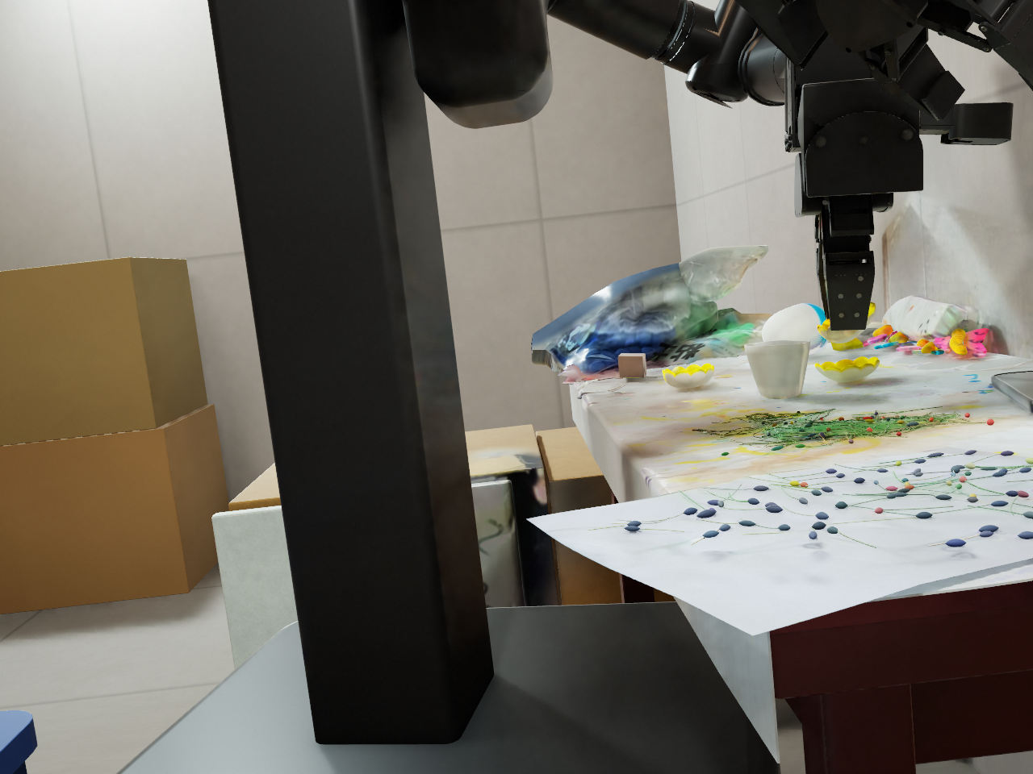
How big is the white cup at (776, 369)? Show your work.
Real size ≈ 5.0 cm
Opposite edges: (751, 369), (806, 369)
Size in pixels = 806 − 751 = 55 px
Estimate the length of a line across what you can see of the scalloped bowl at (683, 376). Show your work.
Real size ≈ 5.2 cm
Opposite edges: (664, 379), (713, 374)
Size in pixels = √((713 − 664)² + (379 − 374)²) = 49 px
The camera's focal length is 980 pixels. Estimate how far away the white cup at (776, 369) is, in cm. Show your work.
Distance from the camera = focal length × real size / size in pixels = 980 × 5.0 / 55 = 89.1 cm
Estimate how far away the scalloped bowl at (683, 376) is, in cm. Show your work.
Distance from the camera = focal length × real size / size in pixels = 980 × 5.2 / 49 = 104.0 cm
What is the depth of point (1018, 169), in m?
0.968
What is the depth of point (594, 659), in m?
1.047
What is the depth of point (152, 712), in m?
1.660
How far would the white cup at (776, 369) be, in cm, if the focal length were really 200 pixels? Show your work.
Distance from the camera = focal length × real size / size in pixels = 200 × 5.0 / 55 = 18.2 cm
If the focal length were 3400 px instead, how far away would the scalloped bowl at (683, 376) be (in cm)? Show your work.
Distance from the camera = focal length × real size / size in pixels = 3400 × 5.2 / 49 = 360.8 cm
